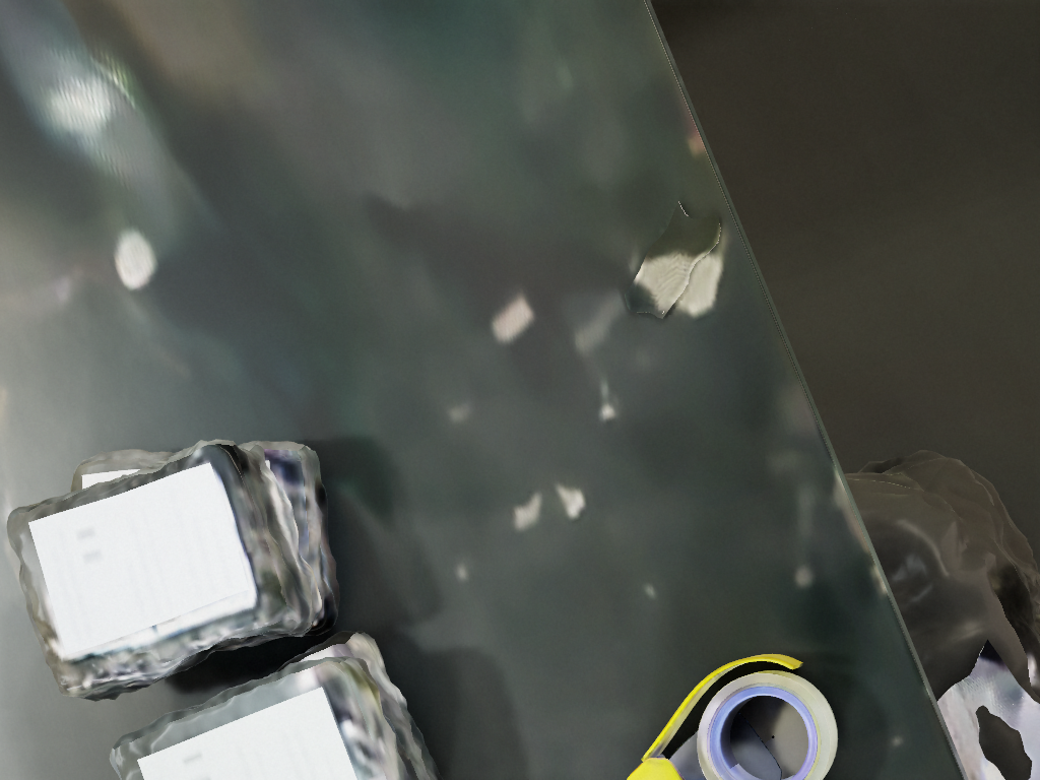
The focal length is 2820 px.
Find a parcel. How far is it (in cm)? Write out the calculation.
Position in the image: (152, 548)
Edge pixels: (28, 614), (295, 522)
Apparent size = sqrt((295 - 28)^2 + (614 - 522)^2) = 282 px
True size: about 19.5 cm
Depth = focal length * true size / apparent size = 2820 * 19.5 / 282 = 195.0 cm
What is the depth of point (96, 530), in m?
1.940
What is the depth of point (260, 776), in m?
1.909
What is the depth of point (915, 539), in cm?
221.2
